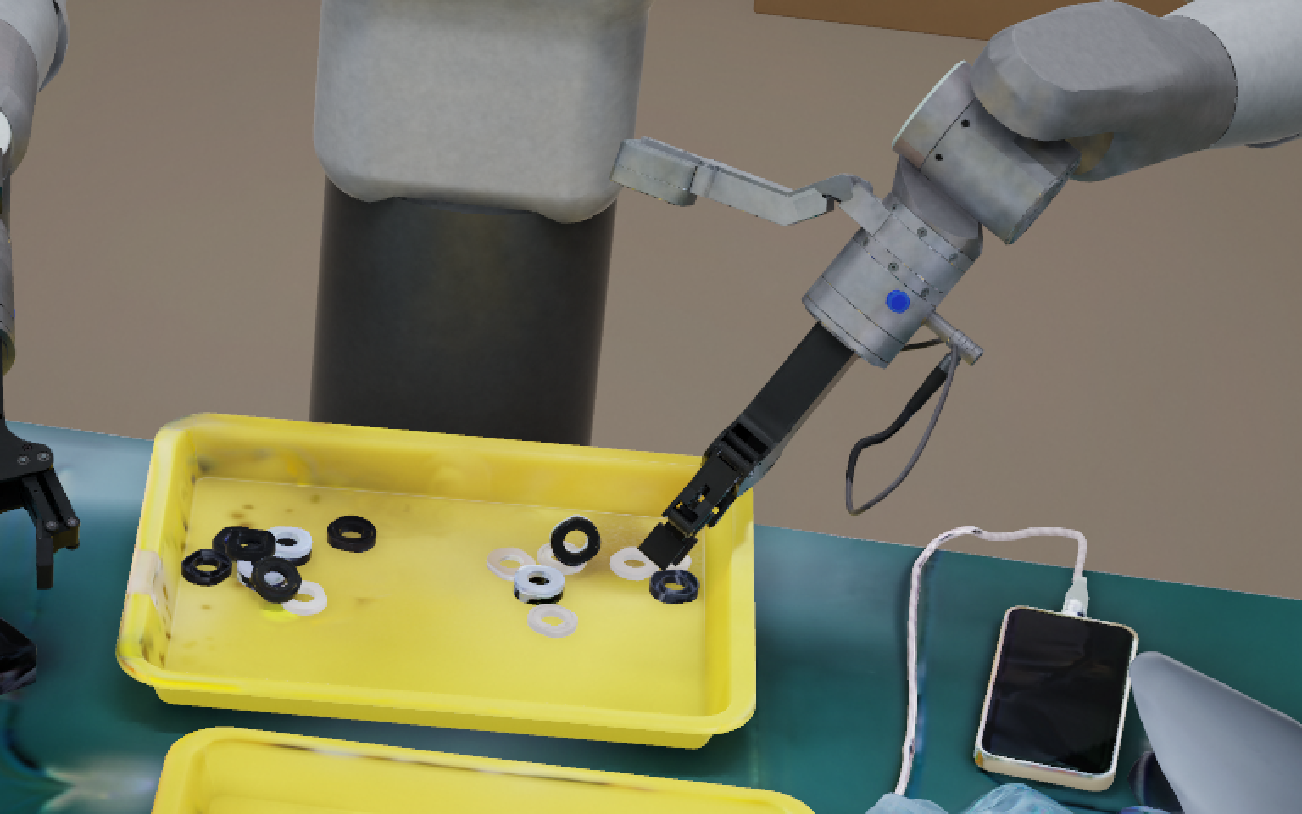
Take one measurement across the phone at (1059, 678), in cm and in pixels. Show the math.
True span ≈ 7.4 cm
Edges: (993, 666), (1129, 692)
Span in the image = √((1129 - 993)² + (692 - 666)²) = 138 px
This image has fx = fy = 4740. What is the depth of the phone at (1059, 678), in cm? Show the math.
Depth = focal length · true span / span in the image = 4740 · 7.4 / 138 = 254.2 cm
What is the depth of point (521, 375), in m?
2.733
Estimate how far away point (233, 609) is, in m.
2.544
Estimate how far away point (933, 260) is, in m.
2.417
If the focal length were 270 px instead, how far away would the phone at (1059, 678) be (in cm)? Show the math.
Depth = focal length · true span / span in the image = 270 · 7.4 / 138 = 14.5 cm
